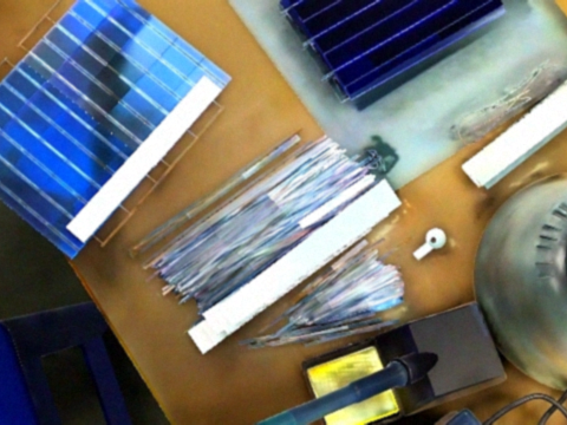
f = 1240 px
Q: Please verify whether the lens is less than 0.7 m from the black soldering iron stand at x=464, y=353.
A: no
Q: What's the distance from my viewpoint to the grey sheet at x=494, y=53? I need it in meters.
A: around 1.128 m
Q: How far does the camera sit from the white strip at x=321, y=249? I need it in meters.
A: around 1.076 m
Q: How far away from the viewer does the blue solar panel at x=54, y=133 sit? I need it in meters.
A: around 1.114 m
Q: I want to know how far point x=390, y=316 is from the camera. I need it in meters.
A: around 1.074 m
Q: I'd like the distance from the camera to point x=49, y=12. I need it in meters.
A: around 1.142 m
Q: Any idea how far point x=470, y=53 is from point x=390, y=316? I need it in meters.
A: around 0.253 m
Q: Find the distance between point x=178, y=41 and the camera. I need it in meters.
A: around 1.133 m
